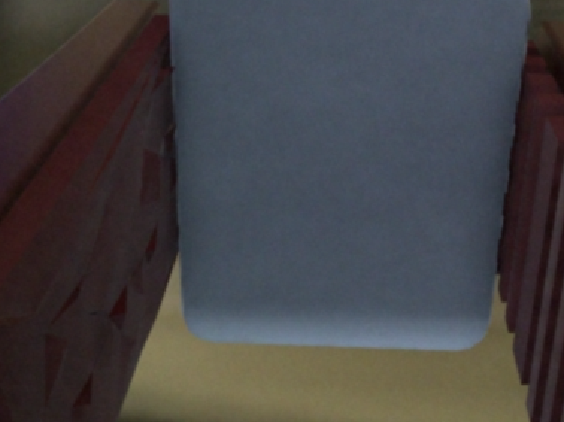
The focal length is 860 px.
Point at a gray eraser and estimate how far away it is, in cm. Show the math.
Position in the image: (400, 46)
Edge pixels: (174, 135), (511, 149)
Apparent span = √((511 − 174)² + (149 − 135)²) = 337 px
Physical span ≈ 2.7 cm
Depth = focal length × physical span ÷ apparent span = 860 × 2.7 ÷ 337 = 6.9 cm
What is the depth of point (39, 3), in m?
0.09
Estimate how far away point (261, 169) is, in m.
0.07
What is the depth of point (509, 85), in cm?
6.9
